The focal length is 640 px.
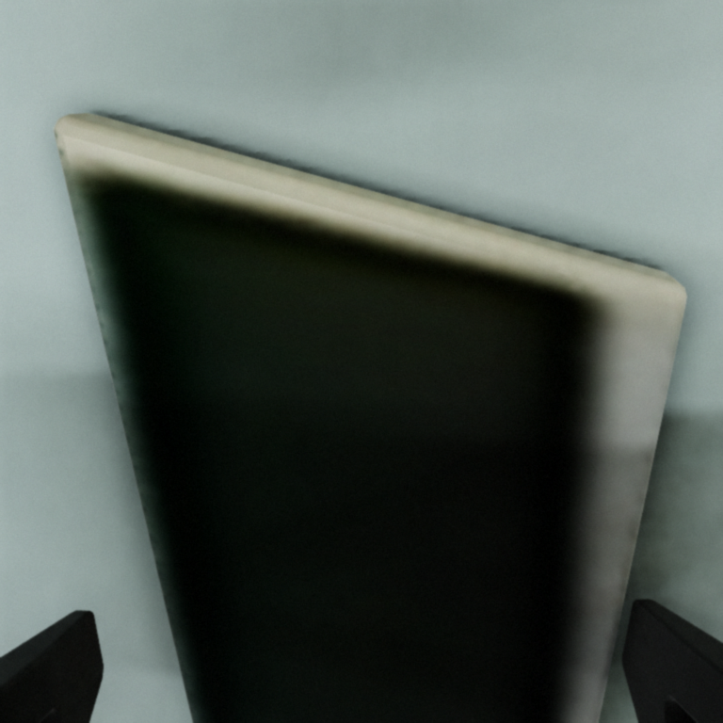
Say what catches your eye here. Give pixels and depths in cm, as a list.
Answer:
- black phone (455, 391): 9.0 cm

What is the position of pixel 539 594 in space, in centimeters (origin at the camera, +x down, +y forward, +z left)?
(3.7, 10.2, -2.8)

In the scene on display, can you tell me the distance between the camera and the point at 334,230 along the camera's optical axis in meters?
0.084

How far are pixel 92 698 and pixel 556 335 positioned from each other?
94 mm

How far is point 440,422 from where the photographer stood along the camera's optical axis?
0.304 ft

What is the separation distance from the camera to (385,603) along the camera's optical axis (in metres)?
0.107

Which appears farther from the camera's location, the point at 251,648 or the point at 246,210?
the point at 251,648

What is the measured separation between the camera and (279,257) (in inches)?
3.42

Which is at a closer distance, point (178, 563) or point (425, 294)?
point (425, 294)

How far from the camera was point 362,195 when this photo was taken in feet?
0.277

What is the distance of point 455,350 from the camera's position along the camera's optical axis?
3.47 inches

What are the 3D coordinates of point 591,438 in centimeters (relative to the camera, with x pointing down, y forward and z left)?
(1.1, 9.0, -3.2)

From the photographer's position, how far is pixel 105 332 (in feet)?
0.313

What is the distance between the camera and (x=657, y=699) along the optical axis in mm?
96

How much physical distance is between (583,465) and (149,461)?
67 millimetres

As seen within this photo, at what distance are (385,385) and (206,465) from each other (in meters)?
0.033

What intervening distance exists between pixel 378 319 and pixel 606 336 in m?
0.030

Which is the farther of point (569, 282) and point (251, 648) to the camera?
point (251, 648)
